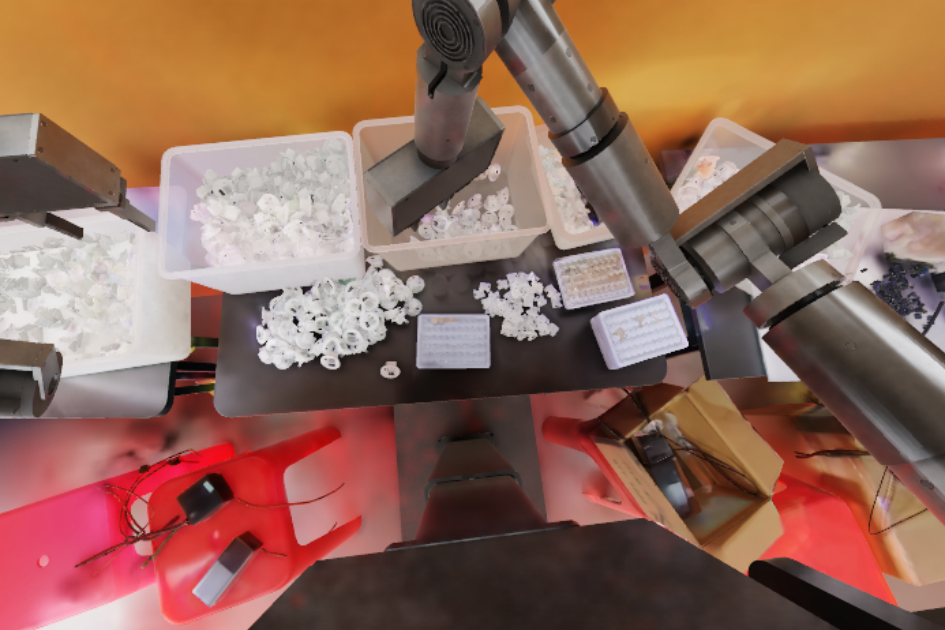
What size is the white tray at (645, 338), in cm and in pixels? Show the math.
Real size ≈ 13.0 cm
Edges: (608, 340), (678, 319)
Size in the image = sqrt((678 - 608)^2 + (340 - 319)^2) = 73 px
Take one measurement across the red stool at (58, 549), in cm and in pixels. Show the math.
Real size ≈ 26.1 cm
Edges: (42, 500), (79, 613)
Size in the image = sqrt((79 - 42)^2 + (613 - 500)^2) = 119 px
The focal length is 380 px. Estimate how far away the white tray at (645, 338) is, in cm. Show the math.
Distance from the camera = focal length * real size / size in the image = 380 * 13.0 / 73 = 67.7 cm
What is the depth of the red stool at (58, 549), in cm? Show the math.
Distance from the camera = focal length * real size / size in the image = 380 * 26.1 / 119 = 83.3 cm
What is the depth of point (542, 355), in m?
0.678
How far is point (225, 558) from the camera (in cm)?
79.7
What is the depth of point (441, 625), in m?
0.188
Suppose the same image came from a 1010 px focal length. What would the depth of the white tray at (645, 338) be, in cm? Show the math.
Distance from the camera = focal length * real size / size in the image = 1010 * 13.0 / 73 = 179.9 cm
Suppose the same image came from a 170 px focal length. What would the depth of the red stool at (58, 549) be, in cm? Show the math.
Distance from the camera = focal length * real size / size in the image = 170 * 26.1 / 119 = 37.3 cm
